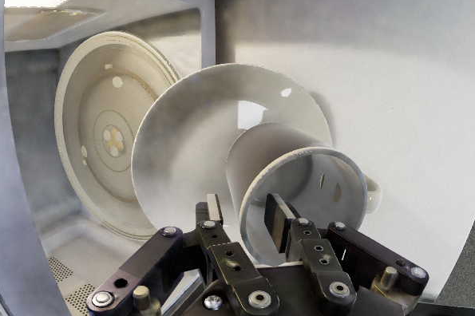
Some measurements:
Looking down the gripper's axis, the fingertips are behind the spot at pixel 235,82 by 2.9 inches.
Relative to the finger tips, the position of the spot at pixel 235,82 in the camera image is higher.
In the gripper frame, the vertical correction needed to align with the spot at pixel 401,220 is 1.5 inches down.
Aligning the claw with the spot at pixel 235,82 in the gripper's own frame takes 0.2 inches right and 3.1 inches up.
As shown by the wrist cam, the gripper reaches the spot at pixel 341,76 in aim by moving up.
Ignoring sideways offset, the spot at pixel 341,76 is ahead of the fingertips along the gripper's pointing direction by 2.7 inches.
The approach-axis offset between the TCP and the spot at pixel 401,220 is 1.1 inches.
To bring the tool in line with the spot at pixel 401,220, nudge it right.
